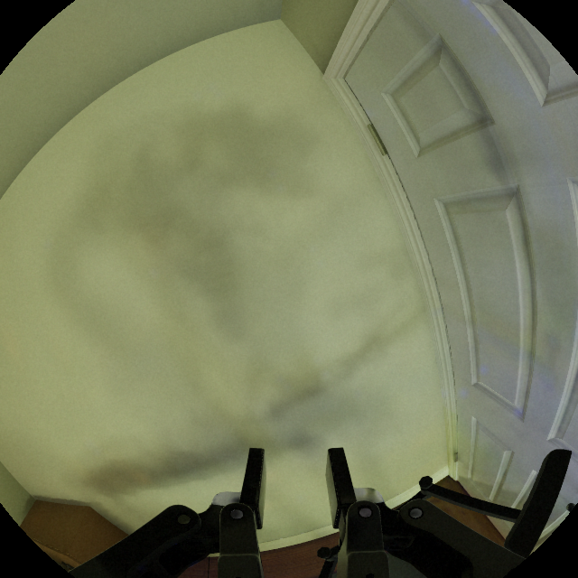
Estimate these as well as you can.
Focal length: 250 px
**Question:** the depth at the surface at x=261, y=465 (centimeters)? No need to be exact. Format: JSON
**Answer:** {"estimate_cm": 9}

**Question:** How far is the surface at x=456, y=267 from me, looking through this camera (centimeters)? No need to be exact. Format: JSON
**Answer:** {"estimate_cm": 53}

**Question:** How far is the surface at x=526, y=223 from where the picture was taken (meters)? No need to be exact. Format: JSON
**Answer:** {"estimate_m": 0.28}

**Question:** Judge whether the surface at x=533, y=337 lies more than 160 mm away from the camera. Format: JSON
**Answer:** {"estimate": true}

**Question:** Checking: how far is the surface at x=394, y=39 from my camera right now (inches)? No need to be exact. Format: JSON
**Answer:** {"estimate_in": 11}

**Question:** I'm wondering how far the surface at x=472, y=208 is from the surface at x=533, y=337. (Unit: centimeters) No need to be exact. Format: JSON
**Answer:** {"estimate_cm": 31}

